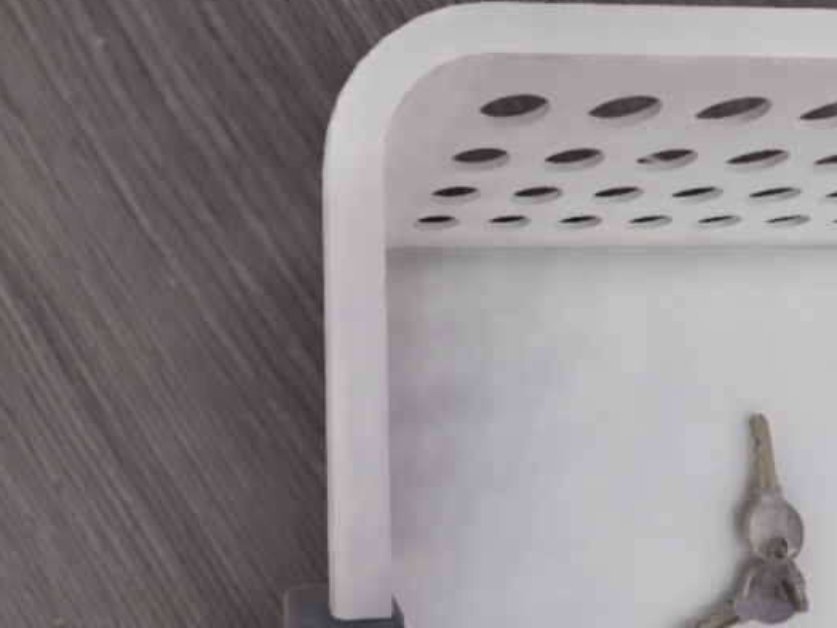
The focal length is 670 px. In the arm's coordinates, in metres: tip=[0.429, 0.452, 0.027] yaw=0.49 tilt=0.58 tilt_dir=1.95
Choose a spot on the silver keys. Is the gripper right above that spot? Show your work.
Silver keys: pixel (777, 513)
Going straight down, the gripper lands at: (316, 529)
Error right in the picture ≈ 0.105 m
Error up in the picture ≈ 0.004 m
Picture right, in the arm's axes = (cos(yaw), sin(yaw)) = (cos(0.49), sin(0.49)) = (0.882, 0.471)
Picture up, in the arm's axes = (-sin(yaw), cos(yaw)) = (-0.471, 0.882)
Move = error right × picture right + error up × picture up = 0.105 × (0.882, 0.471) + 0.004 × (-0.471, 0.882) = (0.091, 0.053) m
Target = tip + move = (0.429, 0.452) + (0.091, 0.053) = (0.520, 0.505) m
Length of the move = √(0.091² + 0.053²) = 0.105 m
Lined up (within 0.02 m)? 0.105 ≥ 0.02, so no
